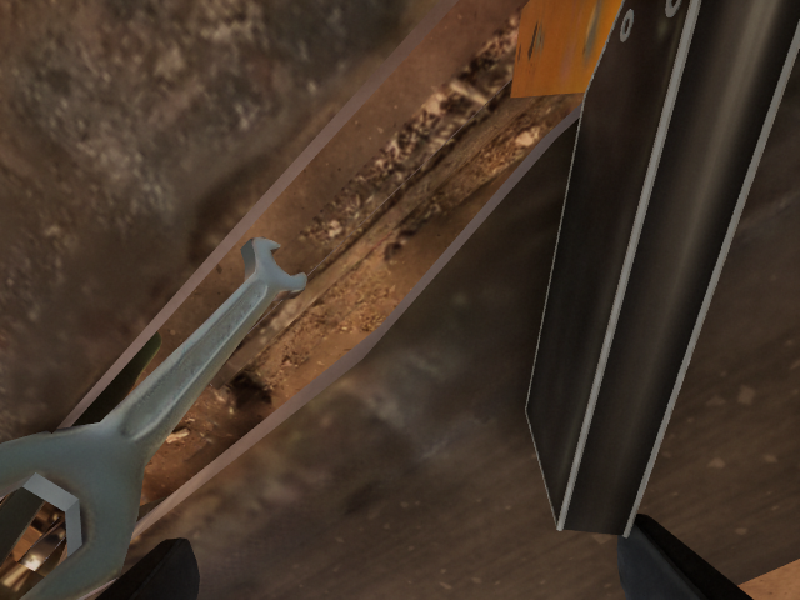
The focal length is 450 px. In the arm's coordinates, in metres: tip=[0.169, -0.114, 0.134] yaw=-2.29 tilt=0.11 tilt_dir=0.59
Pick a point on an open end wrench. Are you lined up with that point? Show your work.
Open end wrench: at (98, 480)
Spot straight below the gripper: (415, 425)
Error right in the image ≈ -0.103 m
Error up in the image ≈ -0.021 m
Image right, in the arm's axes = (cos(yaw), sin(yaw)) = (cos(-2.29), sin(-2.29)) = (-0.659, -0.752)
Image up, in the arm's axes = (-sin(yaw), cos(yaw)) = (0.752, -0.659)
Move = error right × image right + error up × image up = -0.103 × (-0.659, -0.752) + (-0.021) × (0.752, -0.659) = (0.052, 0.091) m
Target = tip + move = (0.169, -0.114) + (0.052, 0.091) = (0.221, -0.023) m
Length of the move = √(0.052² + 0.091²) = 0.105 m
Lined up (within 0.02 m)? 0.105 ≥ 0.02, so no
